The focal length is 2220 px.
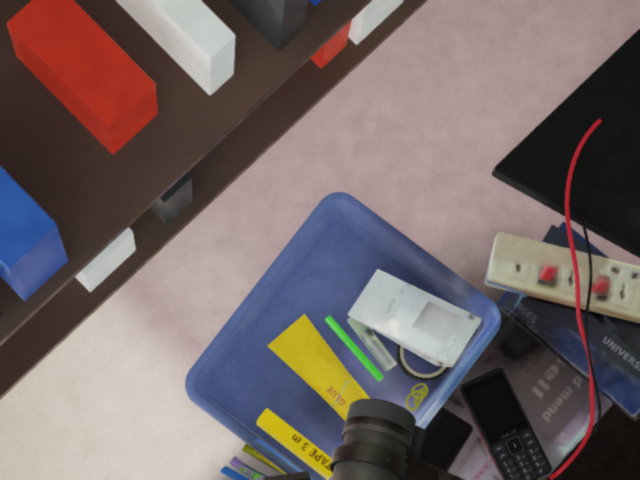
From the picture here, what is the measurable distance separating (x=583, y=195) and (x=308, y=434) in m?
0.353

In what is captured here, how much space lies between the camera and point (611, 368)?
7.012ft

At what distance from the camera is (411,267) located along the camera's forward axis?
215.9 cm

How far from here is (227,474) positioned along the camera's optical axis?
6.960 feet

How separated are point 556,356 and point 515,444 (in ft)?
0.311

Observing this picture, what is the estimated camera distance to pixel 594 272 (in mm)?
2124

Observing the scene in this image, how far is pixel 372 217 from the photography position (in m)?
2.123

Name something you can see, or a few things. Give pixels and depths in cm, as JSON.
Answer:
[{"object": "keypad phone", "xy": [505, 450], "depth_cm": 213.5}, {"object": "white carton", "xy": [406, 323], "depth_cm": 214.0}, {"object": "green stick", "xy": [342, 333], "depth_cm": 215.2}, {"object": "cream power strip", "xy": [520, 264], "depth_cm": 212.2}]

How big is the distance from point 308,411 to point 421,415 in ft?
0.389

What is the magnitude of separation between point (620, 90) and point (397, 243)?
0.908 feet

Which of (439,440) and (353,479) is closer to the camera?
(353,479)

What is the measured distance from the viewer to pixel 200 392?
6.856ft

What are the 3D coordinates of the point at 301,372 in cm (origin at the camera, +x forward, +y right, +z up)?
(213.3, -1.8, -12.7)

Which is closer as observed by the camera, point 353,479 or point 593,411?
point 353,479

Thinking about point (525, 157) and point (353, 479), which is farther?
point (525, 157)

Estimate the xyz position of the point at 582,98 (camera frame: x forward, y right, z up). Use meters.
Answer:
(2.188, 0.258, 0.139)

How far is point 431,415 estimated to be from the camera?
2.090 metres

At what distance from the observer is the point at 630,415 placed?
84.09 inches
